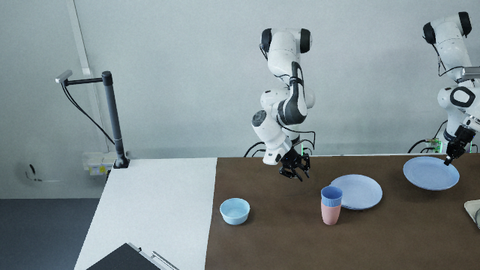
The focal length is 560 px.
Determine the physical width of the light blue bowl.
~0.11 m.

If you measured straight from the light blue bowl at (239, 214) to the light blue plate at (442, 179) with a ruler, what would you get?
~0.85 m.

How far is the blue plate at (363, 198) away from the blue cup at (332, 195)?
~0.19 m.

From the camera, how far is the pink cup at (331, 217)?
~2.17 m.

